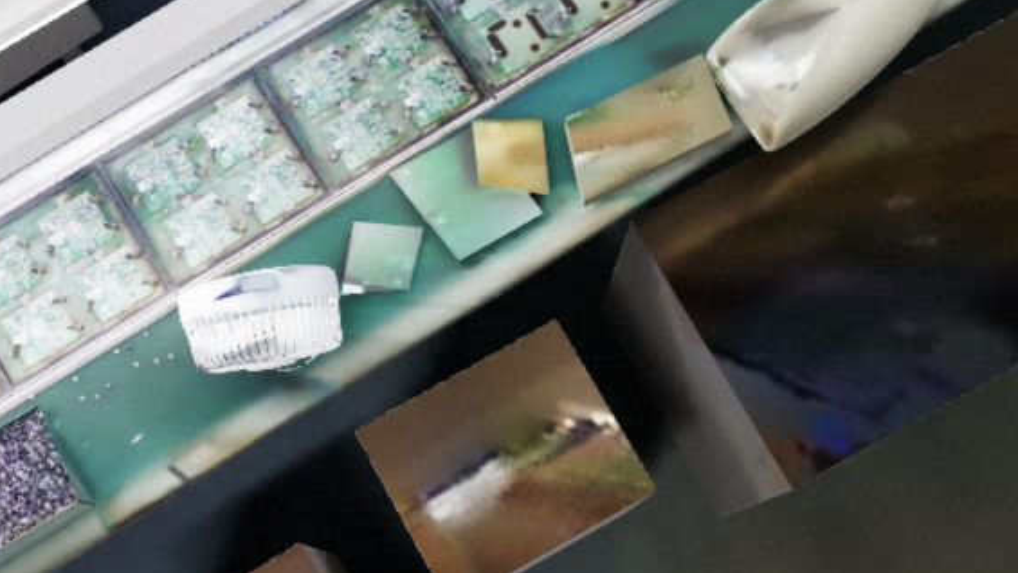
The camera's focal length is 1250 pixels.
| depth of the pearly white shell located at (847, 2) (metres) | 1.98 |
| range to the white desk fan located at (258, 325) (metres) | 1.83 |
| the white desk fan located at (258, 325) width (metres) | 0.23 |
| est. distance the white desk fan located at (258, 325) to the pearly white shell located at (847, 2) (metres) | 1.06 |
